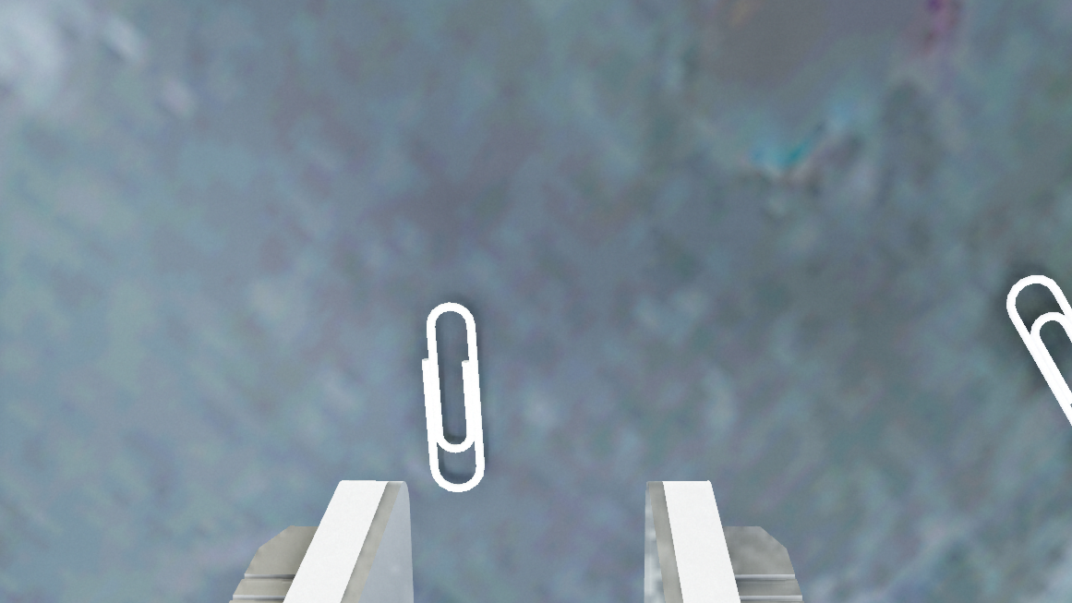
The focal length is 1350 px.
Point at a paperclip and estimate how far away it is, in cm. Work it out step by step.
Position in the image: (470, 379)
Endpoints: (445, 303), (458, 492)
Span in the image = sqrt((458 - 445)**2 + (492 - 303)**2) = 189 px
Physical span ~ 2.8 cm
Distance from the camera = focal length * physical span / span in the image = 1350 * 2.8 / 189 = 20.0 cm
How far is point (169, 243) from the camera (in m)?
0.187
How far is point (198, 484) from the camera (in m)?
0.196
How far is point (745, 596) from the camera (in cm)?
12.8
